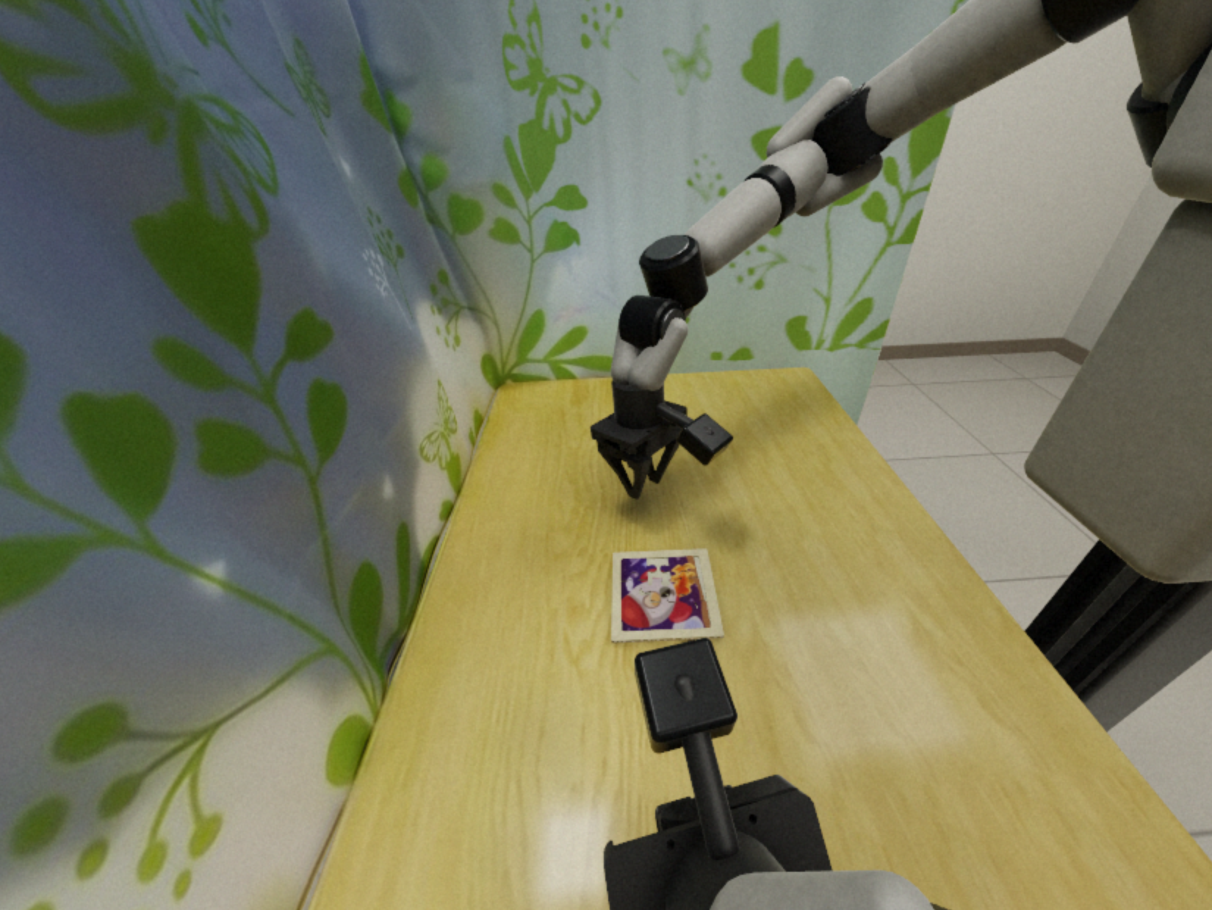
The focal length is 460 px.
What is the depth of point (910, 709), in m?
0.392
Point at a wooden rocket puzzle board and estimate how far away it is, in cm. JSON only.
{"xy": [714, 612], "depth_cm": 46.7}
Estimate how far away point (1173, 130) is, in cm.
33.7
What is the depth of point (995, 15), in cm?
39.5
